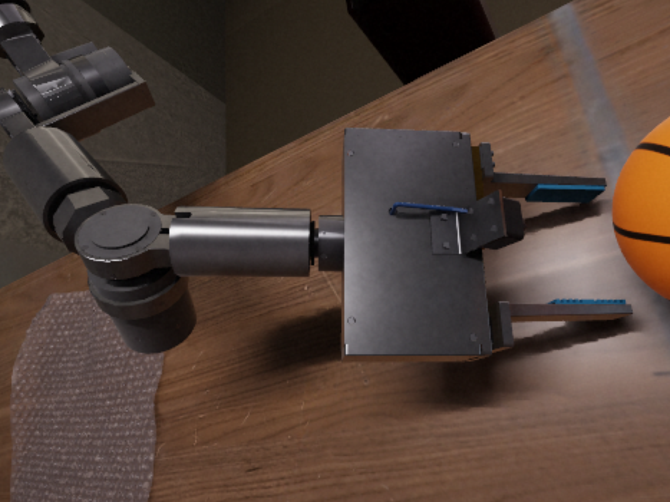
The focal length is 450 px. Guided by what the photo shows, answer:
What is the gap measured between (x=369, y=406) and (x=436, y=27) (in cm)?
45.4

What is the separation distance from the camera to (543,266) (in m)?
0.33

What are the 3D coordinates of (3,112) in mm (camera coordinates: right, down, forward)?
(-287, -121, 408)

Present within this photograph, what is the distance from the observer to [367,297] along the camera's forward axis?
0.26 m

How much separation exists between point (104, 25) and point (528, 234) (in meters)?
1.79

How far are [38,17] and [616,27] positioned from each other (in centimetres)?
165.0

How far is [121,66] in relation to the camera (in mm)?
449

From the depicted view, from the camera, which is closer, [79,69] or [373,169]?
[373,169]

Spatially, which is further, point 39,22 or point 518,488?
point 39,22

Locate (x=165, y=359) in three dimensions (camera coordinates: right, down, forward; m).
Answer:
(-0.198, 0.127, 0.546)

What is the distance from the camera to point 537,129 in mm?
362

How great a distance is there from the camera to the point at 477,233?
0.25m

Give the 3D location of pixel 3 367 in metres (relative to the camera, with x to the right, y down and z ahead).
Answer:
(-0.535, 0.189, 0.765)

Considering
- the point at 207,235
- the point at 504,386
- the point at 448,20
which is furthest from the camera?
the point at 448,20

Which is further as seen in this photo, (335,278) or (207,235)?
(335,278)

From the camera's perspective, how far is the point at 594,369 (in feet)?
0.97

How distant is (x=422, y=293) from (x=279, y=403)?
0.24m

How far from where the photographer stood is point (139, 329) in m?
0.31

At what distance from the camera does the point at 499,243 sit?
249 mm

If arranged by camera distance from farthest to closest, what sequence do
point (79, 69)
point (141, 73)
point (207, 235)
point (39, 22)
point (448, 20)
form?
point (141, 73) > point (39, 22) > point (448, 20) > point (79, 69) > point (207, 235)

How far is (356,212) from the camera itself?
27.2cm

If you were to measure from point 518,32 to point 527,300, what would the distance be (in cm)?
24.2

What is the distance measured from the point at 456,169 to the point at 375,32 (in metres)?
0.35
